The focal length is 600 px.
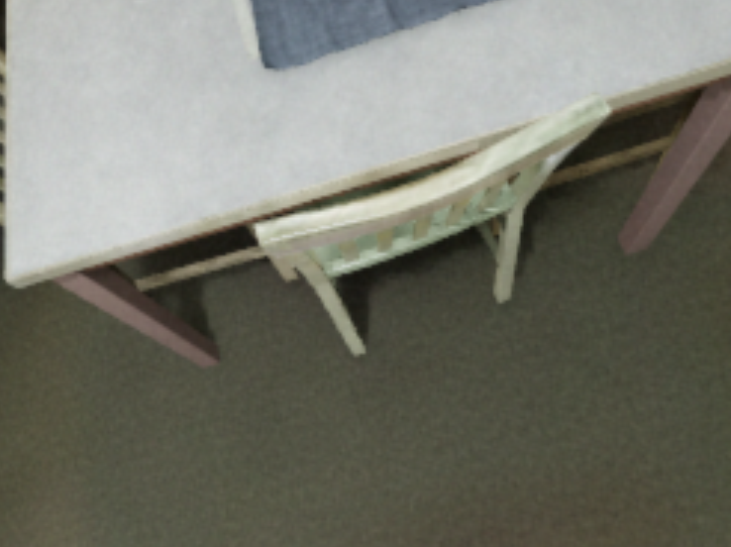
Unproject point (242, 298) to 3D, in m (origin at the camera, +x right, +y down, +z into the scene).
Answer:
(-0.352, 0.070, 1.641)

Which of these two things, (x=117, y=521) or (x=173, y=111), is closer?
(x=173, y=111)

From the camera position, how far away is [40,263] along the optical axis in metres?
0.878

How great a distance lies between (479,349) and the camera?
4.968 feet

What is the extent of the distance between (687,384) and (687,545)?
1.088 ft

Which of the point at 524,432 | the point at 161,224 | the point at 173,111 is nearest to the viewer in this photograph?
the point at 161,224

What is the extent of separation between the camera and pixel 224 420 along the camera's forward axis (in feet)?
5.004

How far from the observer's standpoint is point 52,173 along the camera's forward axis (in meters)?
0.936

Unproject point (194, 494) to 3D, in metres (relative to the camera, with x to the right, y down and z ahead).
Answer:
(-0.434, 0.551, 1.467)

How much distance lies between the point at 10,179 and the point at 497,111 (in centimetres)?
78.2

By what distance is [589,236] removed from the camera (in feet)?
5.195

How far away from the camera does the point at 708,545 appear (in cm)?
131.8

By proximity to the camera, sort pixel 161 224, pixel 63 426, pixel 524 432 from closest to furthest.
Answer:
1. pixel 161 224
2. pixel 524 432
3. pixel 63 426

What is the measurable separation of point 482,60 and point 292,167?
31.7cm

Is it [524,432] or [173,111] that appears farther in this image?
[524,432]

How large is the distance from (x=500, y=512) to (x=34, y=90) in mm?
1281

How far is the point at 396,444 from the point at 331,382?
0.220 m

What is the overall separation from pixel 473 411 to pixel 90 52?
3.682 ft

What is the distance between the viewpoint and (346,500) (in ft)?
4.670

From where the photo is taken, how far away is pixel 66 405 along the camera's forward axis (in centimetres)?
159.2

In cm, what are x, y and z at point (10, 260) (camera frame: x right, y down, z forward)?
(-56.1, -2.1, 88.7)

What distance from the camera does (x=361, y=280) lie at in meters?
1.617

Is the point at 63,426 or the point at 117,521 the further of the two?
the point at 63,426
